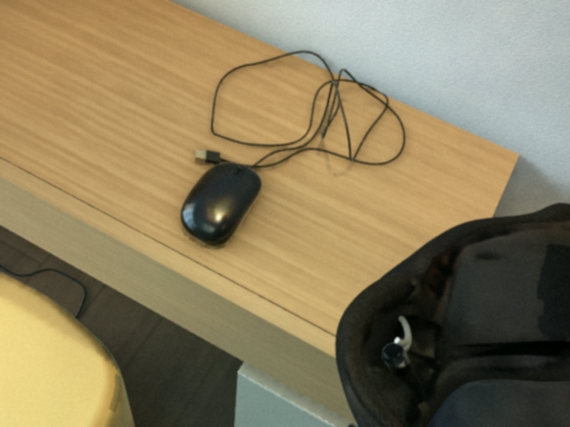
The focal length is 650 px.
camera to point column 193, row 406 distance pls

Approximately 141.0 cm.

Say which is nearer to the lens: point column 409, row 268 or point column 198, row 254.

Point column 409, row 268.

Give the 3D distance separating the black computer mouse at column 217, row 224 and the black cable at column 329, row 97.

Approximately 21.2 cm.

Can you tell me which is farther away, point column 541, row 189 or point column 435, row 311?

Point column 541, row 189.

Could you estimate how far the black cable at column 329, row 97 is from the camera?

Approximately 76.9 cm.

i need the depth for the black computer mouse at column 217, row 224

Approximately 68.4 cm.

